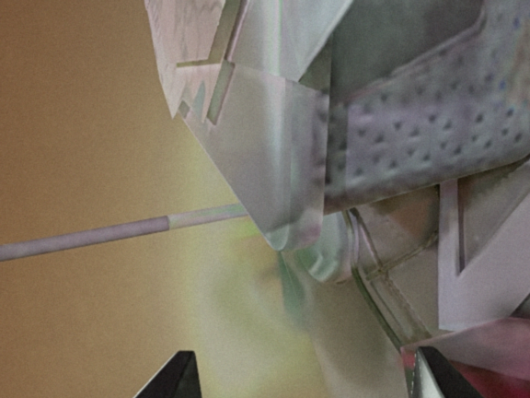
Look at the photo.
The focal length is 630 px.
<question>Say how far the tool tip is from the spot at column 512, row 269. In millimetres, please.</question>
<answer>174mm</answer>
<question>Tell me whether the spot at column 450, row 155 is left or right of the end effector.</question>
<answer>right</answer>
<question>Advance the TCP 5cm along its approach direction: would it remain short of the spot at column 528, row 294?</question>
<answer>yes</answer>
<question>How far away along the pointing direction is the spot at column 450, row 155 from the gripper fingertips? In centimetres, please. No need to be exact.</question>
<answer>12cm</answer>
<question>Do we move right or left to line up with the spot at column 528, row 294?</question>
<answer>right</answer>
